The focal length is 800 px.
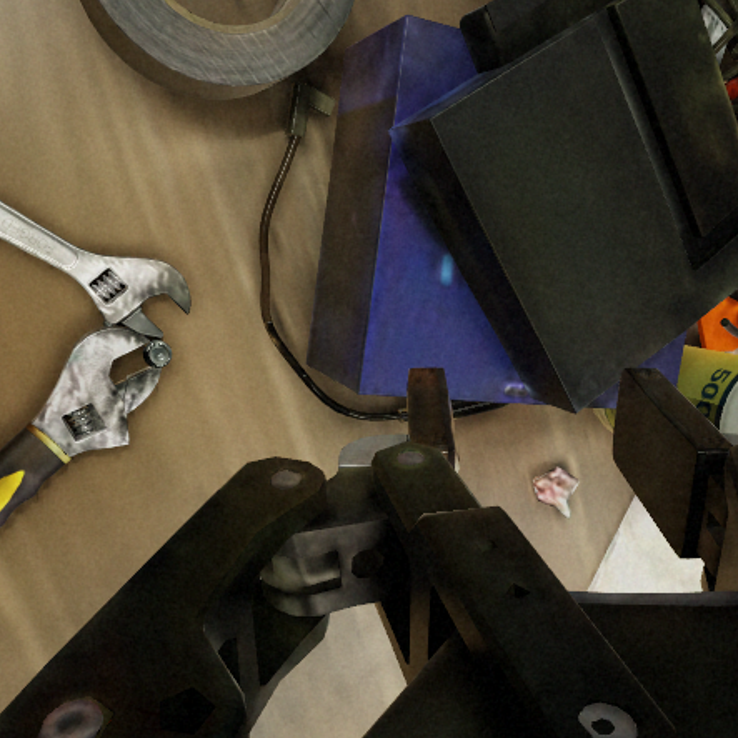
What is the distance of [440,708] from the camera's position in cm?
7.9

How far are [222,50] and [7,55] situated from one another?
10.2 centimetres

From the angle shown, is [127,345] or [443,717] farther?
[127,345]

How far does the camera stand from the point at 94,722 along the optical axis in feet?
0.244

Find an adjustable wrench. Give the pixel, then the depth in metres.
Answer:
(110, 408), 0.404 metres

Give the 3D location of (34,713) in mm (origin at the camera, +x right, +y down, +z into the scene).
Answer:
(-31, 32, 76)

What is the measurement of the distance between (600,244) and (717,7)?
22.3 centimetres

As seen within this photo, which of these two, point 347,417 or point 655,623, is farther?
point 347,417

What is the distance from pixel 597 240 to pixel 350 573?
28.2 cm

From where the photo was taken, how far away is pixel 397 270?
373 mm

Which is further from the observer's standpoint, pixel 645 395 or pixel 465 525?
pixel 645 395

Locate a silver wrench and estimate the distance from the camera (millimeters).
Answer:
(140, 275), 401 millimeters

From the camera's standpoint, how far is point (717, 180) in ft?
1.263

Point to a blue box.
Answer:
[373,339]

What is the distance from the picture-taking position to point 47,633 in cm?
42.6

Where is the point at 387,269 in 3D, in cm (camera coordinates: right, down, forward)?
(0.9, -4.6, 37.1)

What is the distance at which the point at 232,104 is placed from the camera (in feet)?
1.356

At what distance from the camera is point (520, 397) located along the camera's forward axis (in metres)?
0.410

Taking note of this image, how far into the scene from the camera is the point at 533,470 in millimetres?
522

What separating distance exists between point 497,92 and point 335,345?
14.6 centimetres

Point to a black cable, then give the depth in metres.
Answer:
(299, 114), 0.417 metres
